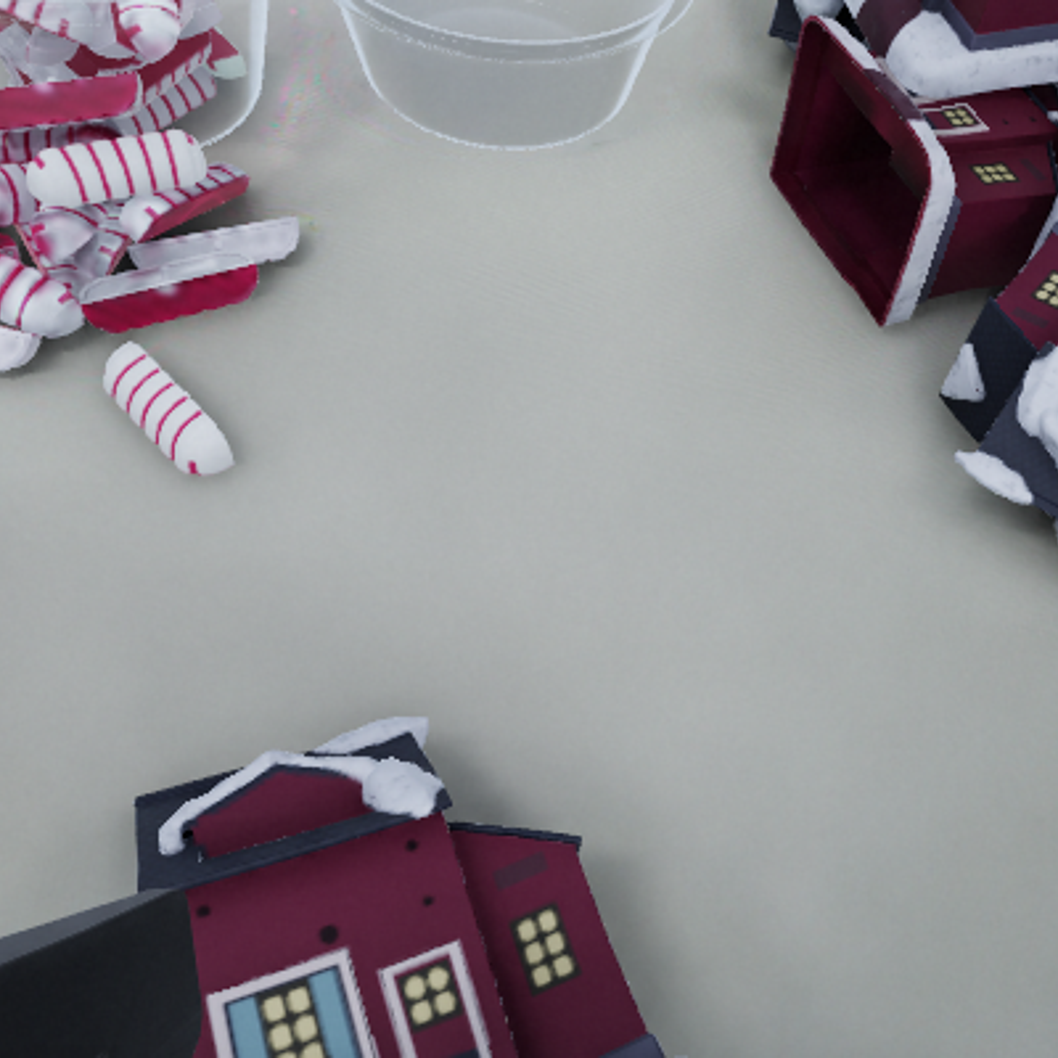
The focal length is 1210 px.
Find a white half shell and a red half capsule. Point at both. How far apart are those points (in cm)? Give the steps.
White half shell: pixel (236, 239), depth ≈ 39.8 cm
Red half capsule: pixel (62, 107), depth ≈ 37.2 cm
Gap in the image plane ≈ 5.6 cm
Depth gap = 39.8 - 37.2 = 2.6 cm
Straight-line distance = √(gap in the image plane² + depth gap²) = √(5.6² + 2.6²) = 6.2 cm
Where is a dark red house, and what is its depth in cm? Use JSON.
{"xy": [850, 181], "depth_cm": 47.5}
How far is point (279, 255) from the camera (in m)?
0.40
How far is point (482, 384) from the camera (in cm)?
39.1
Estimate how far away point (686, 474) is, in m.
0.38
